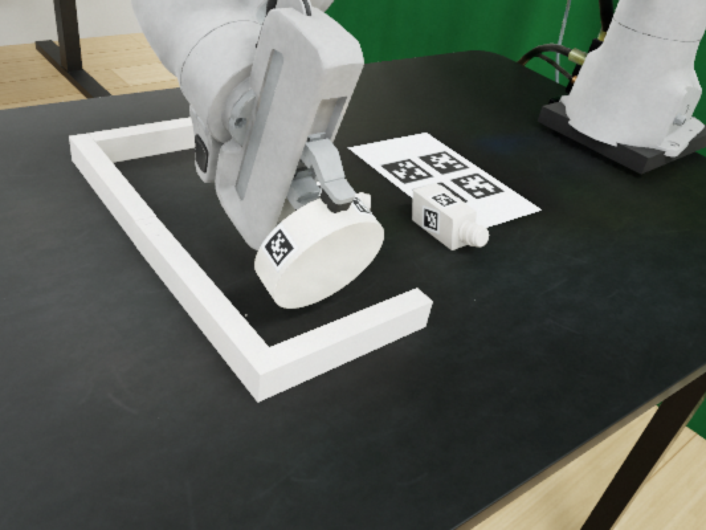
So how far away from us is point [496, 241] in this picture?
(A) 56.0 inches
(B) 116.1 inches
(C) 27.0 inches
(C) 27.0 inches

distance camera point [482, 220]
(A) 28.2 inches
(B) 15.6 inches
(A) 28.2 inches

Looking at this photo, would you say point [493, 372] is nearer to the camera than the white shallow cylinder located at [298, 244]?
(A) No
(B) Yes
(A) No

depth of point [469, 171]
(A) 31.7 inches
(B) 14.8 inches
(A) 31.7 inches

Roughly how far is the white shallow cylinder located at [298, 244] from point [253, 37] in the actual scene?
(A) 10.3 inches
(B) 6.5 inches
(B) 6.5 inches

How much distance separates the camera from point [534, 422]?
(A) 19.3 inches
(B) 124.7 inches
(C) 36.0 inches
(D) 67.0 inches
(A) 19.3 inches

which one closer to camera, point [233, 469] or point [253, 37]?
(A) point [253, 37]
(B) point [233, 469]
(B) point [233, 469]

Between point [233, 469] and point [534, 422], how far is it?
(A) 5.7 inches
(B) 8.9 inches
(B) 8.9 inches

